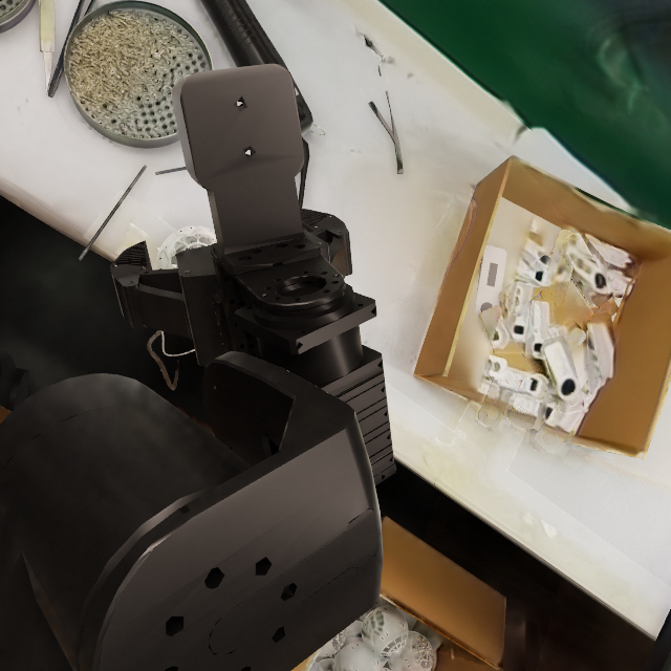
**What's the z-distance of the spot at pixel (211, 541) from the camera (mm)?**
179 millimetres

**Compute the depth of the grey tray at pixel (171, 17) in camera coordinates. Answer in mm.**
561 millimetres

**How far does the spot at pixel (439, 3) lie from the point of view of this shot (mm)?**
649 millimetres

